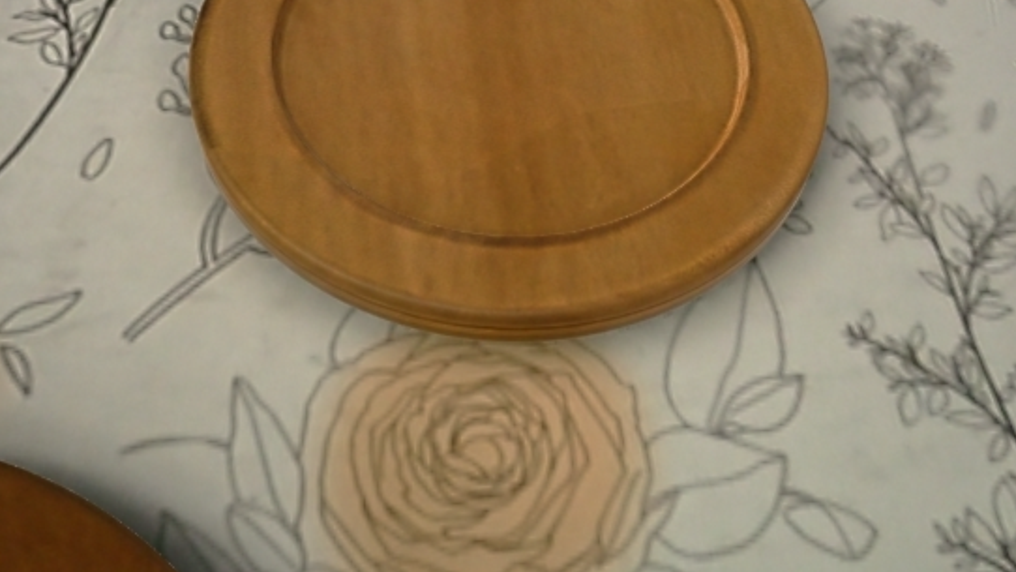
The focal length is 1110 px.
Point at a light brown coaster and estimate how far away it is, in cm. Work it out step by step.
Position in the image: (555, 17)
Edges: (189, 92), (828, 92)
Size in pixels = 828 - 189 = 639 px
Actual size ~ 8.8 cm
Distance from the camera = focal length * actual size / size in pixels = 1110 * 8.8 / 639 = 15.3 cm
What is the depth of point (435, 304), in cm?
13.4
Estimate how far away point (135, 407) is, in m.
0.13
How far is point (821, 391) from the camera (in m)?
0.14
